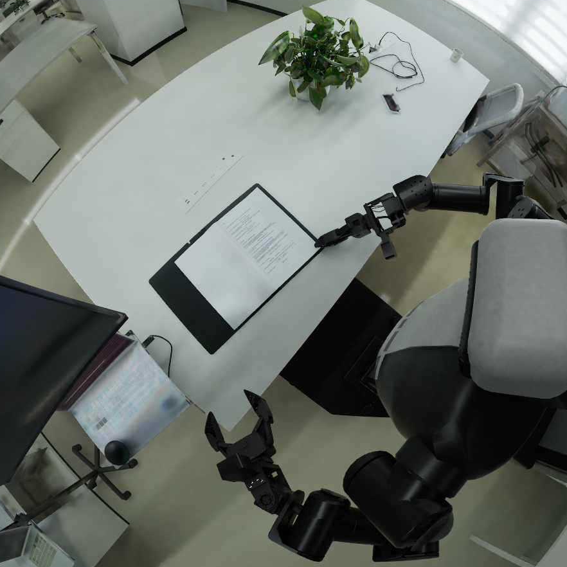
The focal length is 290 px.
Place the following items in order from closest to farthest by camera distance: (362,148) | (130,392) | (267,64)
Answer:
(130,392), (362,148), (267,64)

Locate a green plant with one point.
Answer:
[303, 76]

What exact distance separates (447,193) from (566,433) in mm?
619

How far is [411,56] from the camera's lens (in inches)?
44.44

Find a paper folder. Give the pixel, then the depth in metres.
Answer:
(227, 276), 0.889 metres

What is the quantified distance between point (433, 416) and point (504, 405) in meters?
0.087

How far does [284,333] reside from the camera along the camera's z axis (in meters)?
0.869

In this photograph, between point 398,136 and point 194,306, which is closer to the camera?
point 194,306

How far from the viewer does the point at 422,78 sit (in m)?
1.093

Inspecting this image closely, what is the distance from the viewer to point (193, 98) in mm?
1035

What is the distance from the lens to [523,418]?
0.766ft

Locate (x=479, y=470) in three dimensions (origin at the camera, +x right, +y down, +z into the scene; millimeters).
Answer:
(223, 215, 229)

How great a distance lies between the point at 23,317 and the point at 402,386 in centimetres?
48.2

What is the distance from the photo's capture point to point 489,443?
23.0cm

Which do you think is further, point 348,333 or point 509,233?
point 348,333

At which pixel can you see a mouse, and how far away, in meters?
[115,453], 0.629 meters

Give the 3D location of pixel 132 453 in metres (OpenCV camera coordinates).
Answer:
(-0.444, 0.489, 0.663)

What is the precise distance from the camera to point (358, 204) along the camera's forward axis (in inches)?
37.33

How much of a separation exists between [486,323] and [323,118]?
108.5cm

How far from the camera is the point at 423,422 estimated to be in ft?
0.921
